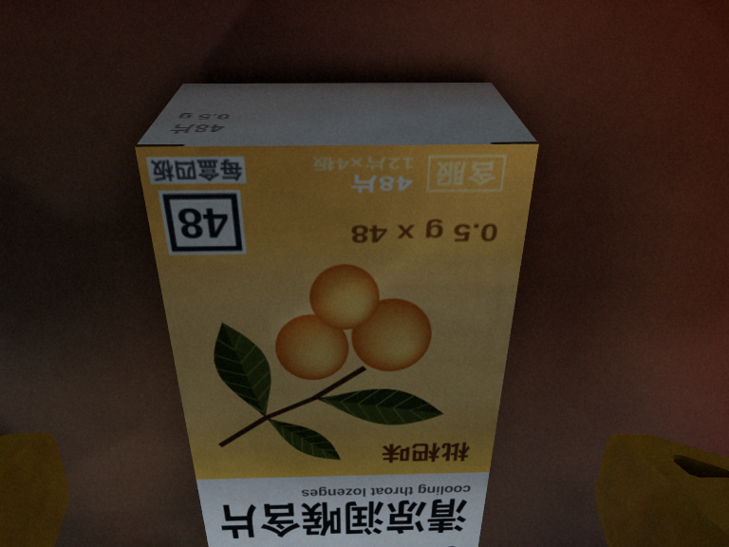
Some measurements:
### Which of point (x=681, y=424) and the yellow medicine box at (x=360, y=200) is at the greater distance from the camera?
Point (x=681, y=424).

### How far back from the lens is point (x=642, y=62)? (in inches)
4.3in.

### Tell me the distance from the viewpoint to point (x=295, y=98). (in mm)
99mm.

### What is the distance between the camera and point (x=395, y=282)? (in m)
0.092m.

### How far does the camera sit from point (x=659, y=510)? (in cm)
8.0cm.

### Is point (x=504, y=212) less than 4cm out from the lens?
No.

